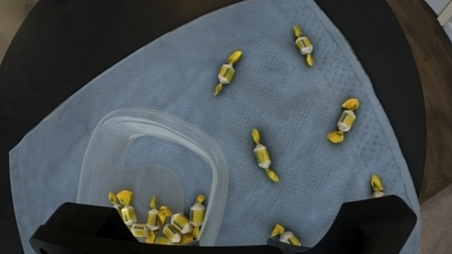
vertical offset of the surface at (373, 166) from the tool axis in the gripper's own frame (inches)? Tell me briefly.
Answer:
0.6 in up relative to the gripper axis.
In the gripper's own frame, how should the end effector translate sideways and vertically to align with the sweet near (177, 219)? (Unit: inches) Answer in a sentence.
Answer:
The alignment correction needed for the sweet near (177, 219) in the end effector's frame is 2.3 in left and 1.8 in down.
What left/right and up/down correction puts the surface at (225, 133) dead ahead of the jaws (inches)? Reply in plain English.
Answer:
0.3 in left and 1.3 in up in the gripper's own frame.
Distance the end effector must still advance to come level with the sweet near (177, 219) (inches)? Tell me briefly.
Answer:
Roughly 2.8 in ahead of the tips.
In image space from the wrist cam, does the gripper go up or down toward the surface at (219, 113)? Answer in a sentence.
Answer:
Shift up, then it points at the surface at (219, 113).
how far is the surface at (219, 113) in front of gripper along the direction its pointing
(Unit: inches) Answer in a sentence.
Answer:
I'd say 5.6 in.
